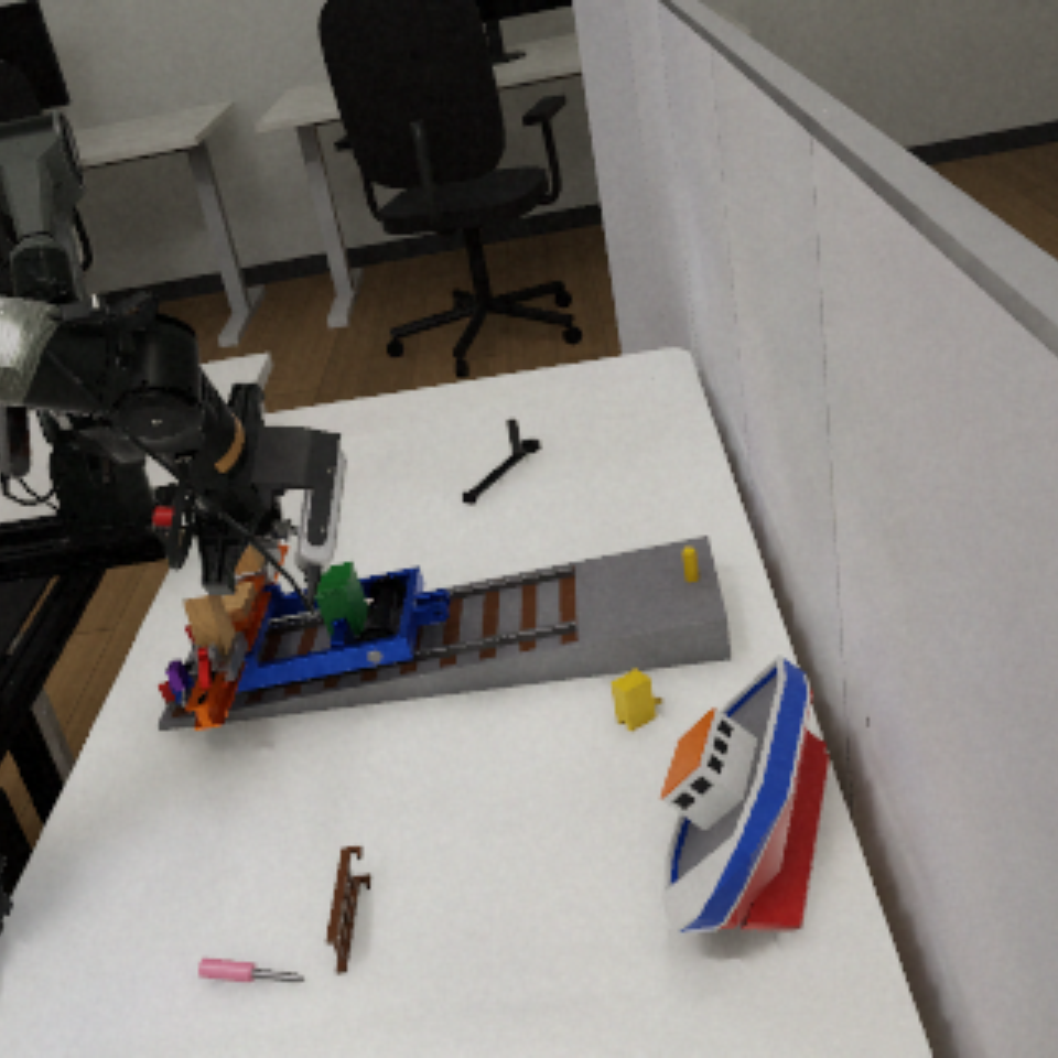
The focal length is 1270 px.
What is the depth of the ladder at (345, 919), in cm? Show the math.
True size ≈ 8.3 cm
Edge pixels: (336, 971), (359, 847)
Size in pixels = √((359 - 336)² + (971 - 847)²) = 126 px
Depth = focal length · true size / size in pixels = 1270 · 8.3 / 126 = 83.7 cm
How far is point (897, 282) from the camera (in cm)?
60.9
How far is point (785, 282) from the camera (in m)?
0.92
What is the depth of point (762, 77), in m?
0.88
